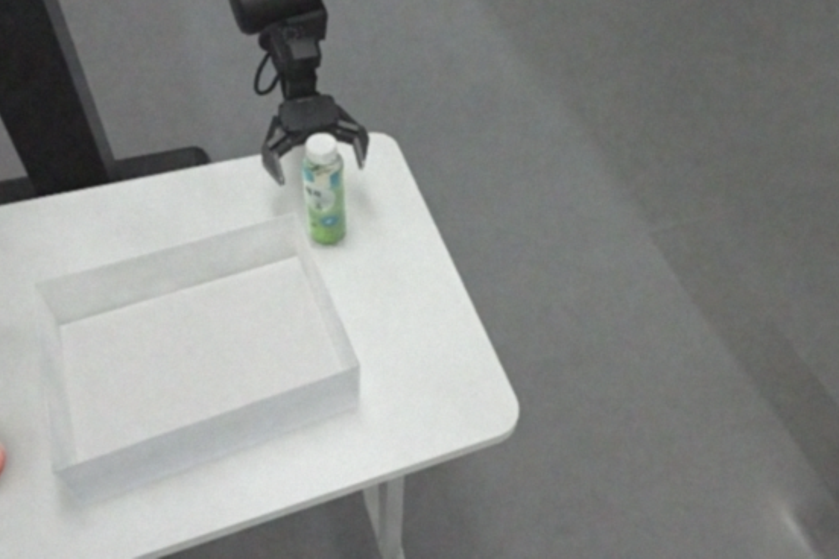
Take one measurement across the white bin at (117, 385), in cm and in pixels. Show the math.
Actual size ≈ 28.2 cm
Opposite edges: (145, 252), (220, 457)
Apparent size = √((220 - 145)² + (457 - 252)²) = 218 px
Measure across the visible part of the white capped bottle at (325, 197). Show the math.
Actual size ≈ 5.6 cm
Opposite edges: (305, 199), (346, 196)
Apparent size = √((346 - 305)² + (199 - 196)²) = 41 px
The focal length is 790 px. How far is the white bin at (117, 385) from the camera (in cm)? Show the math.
Depth = focal length · actual size / apparent size = 790 · 28.2 / 218 = 102.2 cm
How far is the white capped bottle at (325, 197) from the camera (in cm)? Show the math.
Depth = focal length · actual size / apparent size = 790 · 5.6 / 41 = 107.9 cm
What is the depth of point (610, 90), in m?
2.737
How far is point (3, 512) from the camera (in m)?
0.863
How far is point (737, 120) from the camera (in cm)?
267.3
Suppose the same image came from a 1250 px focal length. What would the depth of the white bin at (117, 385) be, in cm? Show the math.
Depth = focal length · actual size / apparent size = 1250 · 28.2 / 218 = 161.7 cm
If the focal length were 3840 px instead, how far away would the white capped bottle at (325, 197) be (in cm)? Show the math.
Depth = focal length · actual size / apparent size = 3840 · 5.6 / 41 = 524.5 cm
